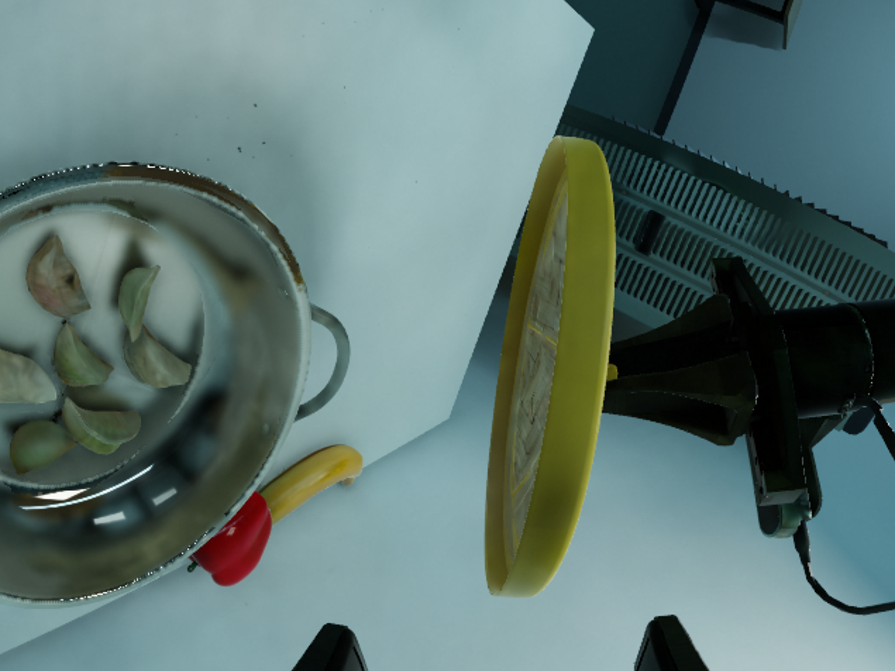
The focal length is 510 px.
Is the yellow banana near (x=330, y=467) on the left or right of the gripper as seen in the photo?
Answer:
The yellow banana near (x=330, y=467)? left.
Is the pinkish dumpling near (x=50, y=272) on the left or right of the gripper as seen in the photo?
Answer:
The pinkish dumpling near (x=50, y=272)? left.
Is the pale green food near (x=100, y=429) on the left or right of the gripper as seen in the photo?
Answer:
The pale green food near (x=100, y=429)? left.
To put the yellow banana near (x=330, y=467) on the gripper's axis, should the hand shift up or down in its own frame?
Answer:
Move down.
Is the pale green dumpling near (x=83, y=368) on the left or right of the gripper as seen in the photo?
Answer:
The pale green dumpling near (x=83, y=368)? left.
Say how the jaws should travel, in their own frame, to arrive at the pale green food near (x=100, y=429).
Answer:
The gripper should go 24.9 cm to the left, 4.8 cm down and 14.0 cm forward.
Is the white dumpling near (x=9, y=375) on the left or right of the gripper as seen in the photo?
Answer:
The white dumpling near (x=9, y=375)? left.
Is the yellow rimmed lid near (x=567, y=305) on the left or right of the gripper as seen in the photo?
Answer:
The yellow rimmed lid near (x=567, y=305)? right.
